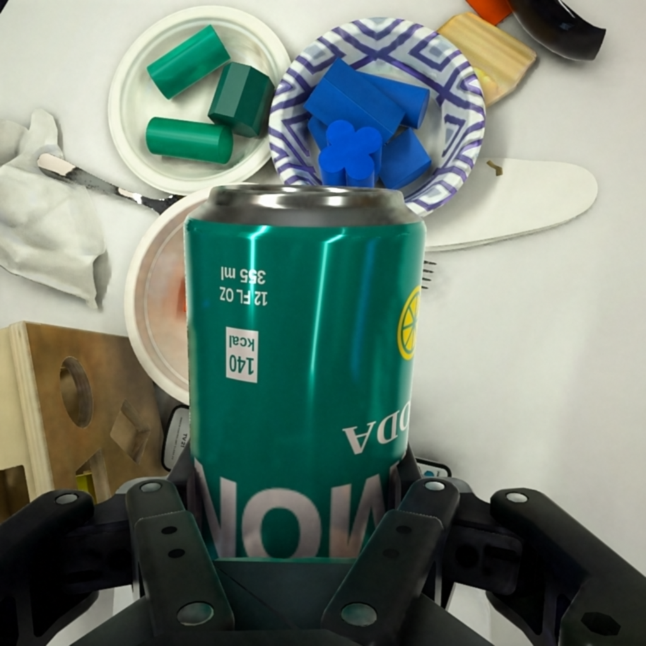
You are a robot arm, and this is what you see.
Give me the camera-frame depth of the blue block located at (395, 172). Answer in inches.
16.9 inches or so.

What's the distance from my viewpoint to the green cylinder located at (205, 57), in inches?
Maybe 18.0 inches.

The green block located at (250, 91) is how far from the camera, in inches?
17.2 inches, roughly.

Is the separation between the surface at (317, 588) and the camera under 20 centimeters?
yes

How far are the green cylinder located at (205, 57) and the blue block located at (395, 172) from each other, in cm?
I get 17.1 centimeters.

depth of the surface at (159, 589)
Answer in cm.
Maybe 10.1 centimeters.

